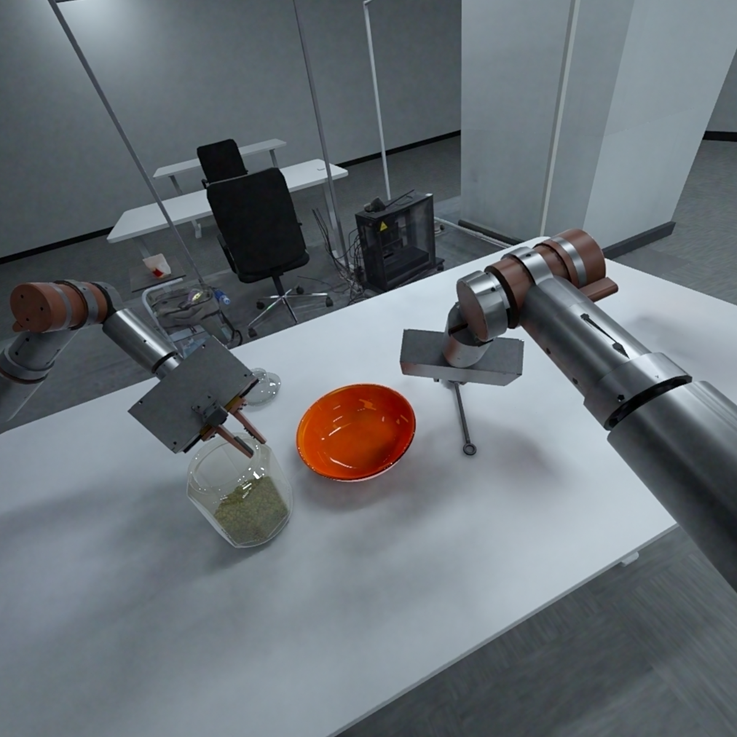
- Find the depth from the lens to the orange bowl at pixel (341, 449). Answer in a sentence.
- The orange bowl at pixel (341, 449) sits about 613 mm away.
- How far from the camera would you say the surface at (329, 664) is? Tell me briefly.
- 401 mm, roughly.
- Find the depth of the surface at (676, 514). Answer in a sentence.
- That's 173 mm.
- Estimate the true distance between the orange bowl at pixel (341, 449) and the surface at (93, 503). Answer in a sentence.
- It's about 464 mm.
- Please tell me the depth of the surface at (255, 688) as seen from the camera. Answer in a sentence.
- That's 395 mm.
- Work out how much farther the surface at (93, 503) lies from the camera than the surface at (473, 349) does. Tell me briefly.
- Roughly 304 mm.
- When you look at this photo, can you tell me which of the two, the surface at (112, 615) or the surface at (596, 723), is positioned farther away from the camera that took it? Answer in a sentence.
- The farther one is the surface at (596, 723).
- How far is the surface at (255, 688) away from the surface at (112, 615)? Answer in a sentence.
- My estimate is 243 mm.
